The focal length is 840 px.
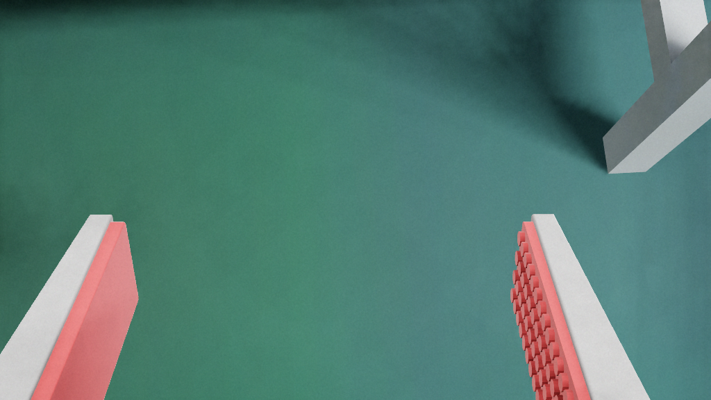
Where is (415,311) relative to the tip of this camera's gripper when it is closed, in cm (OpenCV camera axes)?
(6.7, 10.4, 63.8)

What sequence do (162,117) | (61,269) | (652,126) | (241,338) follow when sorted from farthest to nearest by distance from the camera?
(162,117), (241,338), (652,126), (61,269)

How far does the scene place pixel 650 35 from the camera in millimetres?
751

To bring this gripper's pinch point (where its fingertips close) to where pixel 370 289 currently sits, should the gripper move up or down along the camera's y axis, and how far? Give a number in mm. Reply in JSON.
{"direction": "down", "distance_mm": 83}

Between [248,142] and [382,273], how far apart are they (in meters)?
0.20

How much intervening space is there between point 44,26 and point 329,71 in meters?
0.31

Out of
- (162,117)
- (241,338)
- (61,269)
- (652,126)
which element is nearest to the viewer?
(61,269)

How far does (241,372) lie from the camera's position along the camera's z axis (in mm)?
813

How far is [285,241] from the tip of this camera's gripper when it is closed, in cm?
65.7

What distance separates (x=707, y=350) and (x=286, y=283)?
1.385 ft

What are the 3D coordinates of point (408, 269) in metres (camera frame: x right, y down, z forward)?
(0.053, 0.070, 0.845)

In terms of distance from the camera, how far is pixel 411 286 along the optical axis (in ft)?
2.76

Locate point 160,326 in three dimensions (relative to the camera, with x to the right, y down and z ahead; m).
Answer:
(-0.191, 0.124, 0.823)

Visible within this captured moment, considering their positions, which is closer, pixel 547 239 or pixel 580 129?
pixel 547 239

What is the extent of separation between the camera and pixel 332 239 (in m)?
0.85

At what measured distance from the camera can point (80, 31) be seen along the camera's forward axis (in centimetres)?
90.3

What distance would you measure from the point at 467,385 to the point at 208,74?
41.7 centimetres

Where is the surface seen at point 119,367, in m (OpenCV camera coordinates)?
(-0.228, 0.162, 0.811)

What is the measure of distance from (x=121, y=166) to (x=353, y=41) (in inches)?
10.96

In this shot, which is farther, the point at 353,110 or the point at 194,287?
the point at 353,110

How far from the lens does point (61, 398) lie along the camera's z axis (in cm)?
14.0

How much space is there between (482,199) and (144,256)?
0.35 metres

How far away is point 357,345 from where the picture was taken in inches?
32.41

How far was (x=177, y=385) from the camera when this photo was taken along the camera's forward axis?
80.8 cm

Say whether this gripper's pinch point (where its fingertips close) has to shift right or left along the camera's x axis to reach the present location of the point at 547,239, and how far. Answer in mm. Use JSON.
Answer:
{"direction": "right", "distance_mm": 46}

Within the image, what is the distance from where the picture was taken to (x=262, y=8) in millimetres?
917
